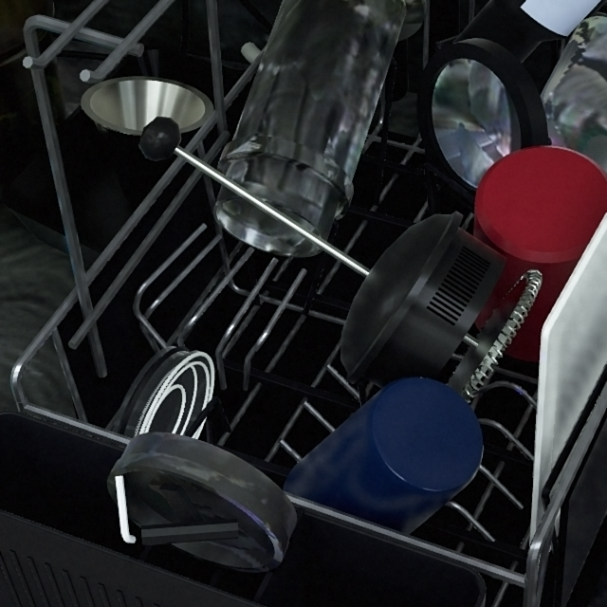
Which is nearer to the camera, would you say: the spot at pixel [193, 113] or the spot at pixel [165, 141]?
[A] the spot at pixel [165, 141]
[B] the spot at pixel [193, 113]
A
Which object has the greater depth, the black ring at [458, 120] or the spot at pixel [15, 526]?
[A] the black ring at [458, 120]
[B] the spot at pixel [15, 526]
A
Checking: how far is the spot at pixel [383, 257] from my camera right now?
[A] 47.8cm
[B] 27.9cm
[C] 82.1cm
C
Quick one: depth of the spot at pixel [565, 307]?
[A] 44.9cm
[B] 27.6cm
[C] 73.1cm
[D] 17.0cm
C
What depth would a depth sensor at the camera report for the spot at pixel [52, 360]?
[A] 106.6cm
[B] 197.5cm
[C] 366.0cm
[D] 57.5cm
A
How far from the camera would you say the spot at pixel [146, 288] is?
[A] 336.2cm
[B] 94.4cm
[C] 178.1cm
B
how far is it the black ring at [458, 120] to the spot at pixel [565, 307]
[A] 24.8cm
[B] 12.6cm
A
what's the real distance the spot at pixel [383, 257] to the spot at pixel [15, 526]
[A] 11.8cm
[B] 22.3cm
B
